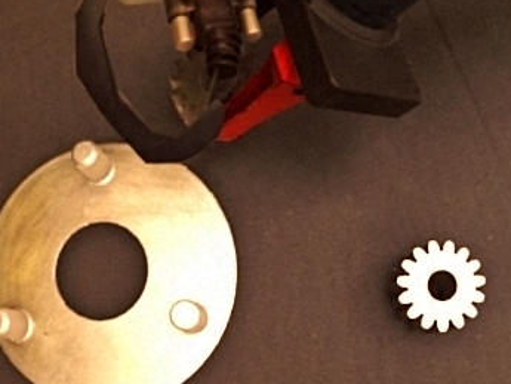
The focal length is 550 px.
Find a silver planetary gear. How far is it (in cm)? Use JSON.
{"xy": [411, 292], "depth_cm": 24.0}
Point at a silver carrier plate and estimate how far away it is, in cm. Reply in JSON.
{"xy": [15, 295], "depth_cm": 25.6}
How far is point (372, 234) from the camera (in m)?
0.28
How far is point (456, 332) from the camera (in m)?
0.26
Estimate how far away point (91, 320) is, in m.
0.25
